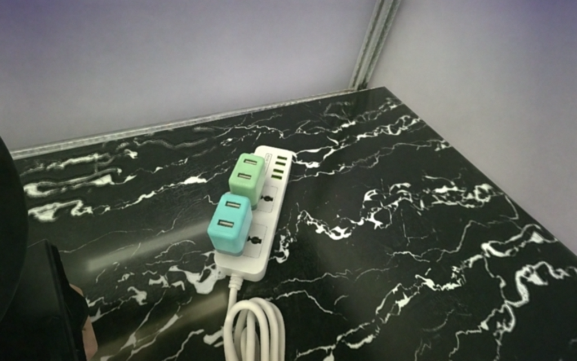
> Quick one: depth of the coiled white cable at pixel column 248, row 349? Measure in cm.
Looks like 16.9 centimeters.
> Is the spot at column 316, row 159 less than 50 centimeters out from the lens?
Yep
> Where along the depth axis is the light blue block at pixel column 229, row 223, counting from the camera? Measure in cm.
Looks like 18.2 centimeters.
> Compared with the green block at pixel column 251, row 184, is the spot at column 531, row 49 farther from the camera?
Yep
> Is distance camera to the spot at column 45, row 52 smaller than 52 centimeters?
Yep
